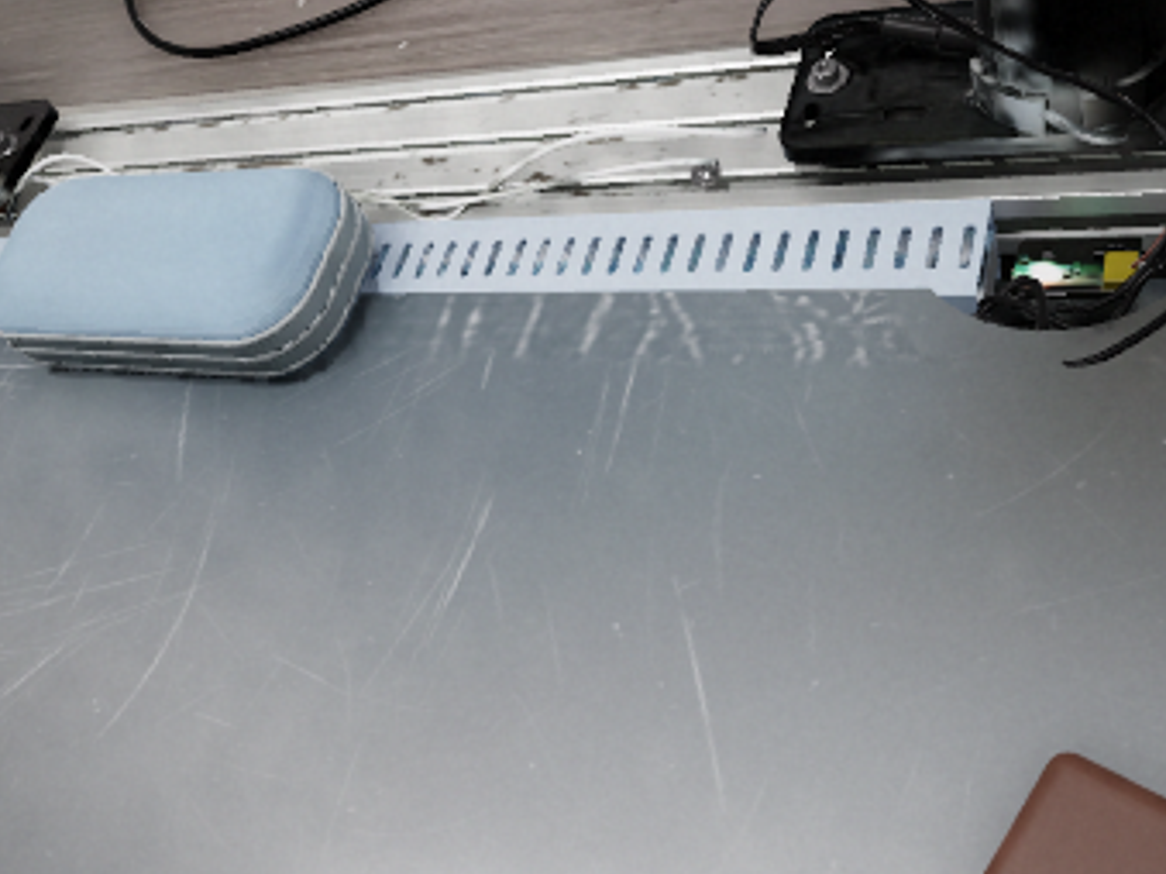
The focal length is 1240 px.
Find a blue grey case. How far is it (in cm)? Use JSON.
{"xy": [259, 304], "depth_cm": 47.8}
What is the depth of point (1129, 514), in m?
0.36
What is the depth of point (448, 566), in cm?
43.3
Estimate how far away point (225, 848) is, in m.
0.41
